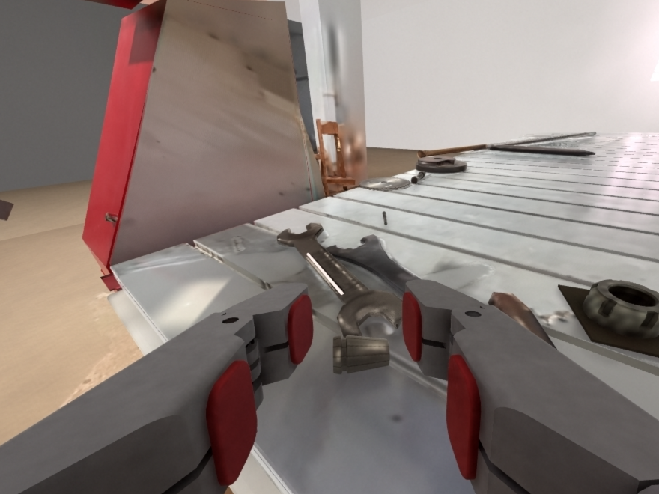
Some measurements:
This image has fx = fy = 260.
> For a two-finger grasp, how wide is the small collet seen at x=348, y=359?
2.0cm
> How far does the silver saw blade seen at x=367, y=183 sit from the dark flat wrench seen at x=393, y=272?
39.0cm
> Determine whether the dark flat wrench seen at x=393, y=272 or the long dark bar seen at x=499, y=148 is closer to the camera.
The dark flat wrench
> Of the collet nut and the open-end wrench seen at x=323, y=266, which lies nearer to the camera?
The collet nut
